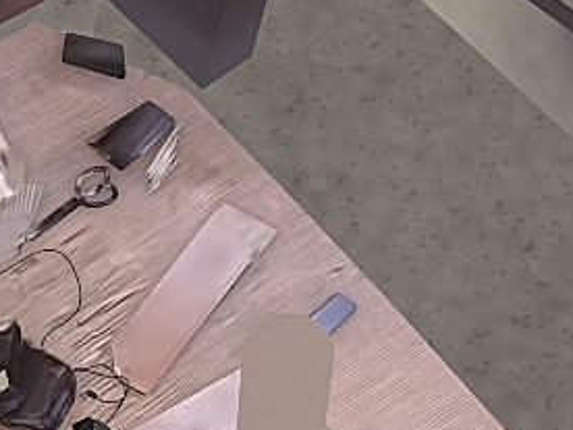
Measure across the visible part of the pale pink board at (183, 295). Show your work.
Actual size ≈ 12.4 cm
Opposite edges: (162, 278), (209, 316)
Apparent size = √((209 - 162)² + (316 - 278)²) = 60 px
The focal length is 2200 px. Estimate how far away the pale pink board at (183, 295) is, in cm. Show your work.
Distance from the camera = focal length × actual size / apparent size = 2200 × 12.4 / 60 = 454.7 cm
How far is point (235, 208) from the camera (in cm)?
459.1
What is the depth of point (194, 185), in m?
4.62
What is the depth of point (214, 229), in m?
4.56
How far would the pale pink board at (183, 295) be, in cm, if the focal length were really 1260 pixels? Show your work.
Distance from the camera = focal length × actual size / apparent size = 1260 × 12.4 / 60 = 260.4 cm
